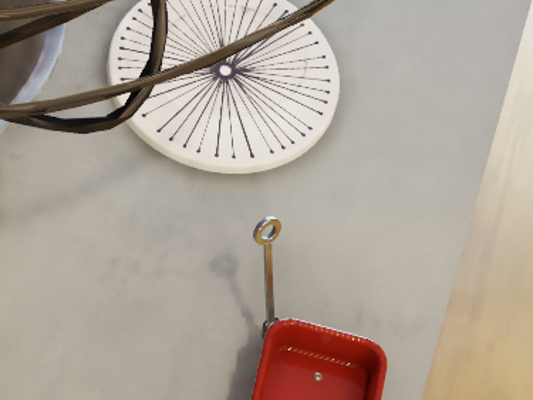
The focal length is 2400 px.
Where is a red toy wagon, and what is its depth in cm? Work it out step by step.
Position in the image: (300, 365)
Edge pixels: (258, 361), (386, 374)
Size in the image = √((386 - 258)² + (374 - 361)²) = 129 px
True size ≈ 5.1 cm
Distance from the camera = focal length · true size / size in the image = 2400 · 5.1 / 129 = 94.9 cm
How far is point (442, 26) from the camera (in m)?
1.104
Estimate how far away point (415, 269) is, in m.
1.027
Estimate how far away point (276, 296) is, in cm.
101.0
